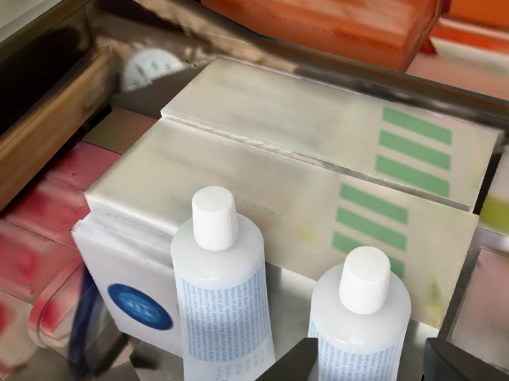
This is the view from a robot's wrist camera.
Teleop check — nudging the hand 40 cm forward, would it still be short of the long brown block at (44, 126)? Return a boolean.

False

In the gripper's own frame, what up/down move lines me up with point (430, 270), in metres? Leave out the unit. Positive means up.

-0.03

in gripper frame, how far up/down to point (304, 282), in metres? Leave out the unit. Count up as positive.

-0.03

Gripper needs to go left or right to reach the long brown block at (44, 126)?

left

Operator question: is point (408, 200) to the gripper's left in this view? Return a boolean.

False

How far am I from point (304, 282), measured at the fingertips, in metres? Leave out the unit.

0.10

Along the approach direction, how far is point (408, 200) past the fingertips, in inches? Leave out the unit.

5

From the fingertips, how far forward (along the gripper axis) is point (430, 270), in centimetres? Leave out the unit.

9

